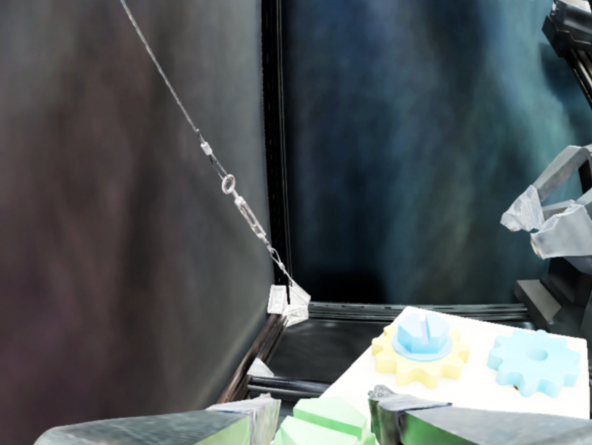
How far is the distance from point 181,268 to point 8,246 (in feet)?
0.50

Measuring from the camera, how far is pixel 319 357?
0.40 metres

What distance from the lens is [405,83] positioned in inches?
15.29

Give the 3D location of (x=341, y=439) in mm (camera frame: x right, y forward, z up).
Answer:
(12, 93, -64)

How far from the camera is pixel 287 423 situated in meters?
0.10

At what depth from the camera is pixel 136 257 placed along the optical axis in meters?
0.21

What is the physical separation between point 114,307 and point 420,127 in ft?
1.20

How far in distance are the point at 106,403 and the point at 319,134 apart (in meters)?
0.36

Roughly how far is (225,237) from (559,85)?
0.52 metres

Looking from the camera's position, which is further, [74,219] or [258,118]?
[258,118]

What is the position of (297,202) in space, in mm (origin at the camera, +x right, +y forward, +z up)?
(1, 467, 26)

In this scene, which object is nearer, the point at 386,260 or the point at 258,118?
the point at 258,118

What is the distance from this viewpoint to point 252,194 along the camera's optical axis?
412 mm

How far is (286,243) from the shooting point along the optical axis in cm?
46.4

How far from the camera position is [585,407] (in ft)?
0.37

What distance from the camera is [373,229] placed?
458 mm

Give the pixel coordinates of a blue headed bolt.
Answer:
(410, 334)

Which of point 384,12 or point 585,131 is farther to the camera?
point 585,131

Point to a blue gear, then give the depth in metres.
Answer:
(532, 357), 0.158 metres

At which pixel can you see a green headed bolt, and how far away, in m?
(319, 434), 0.095 m
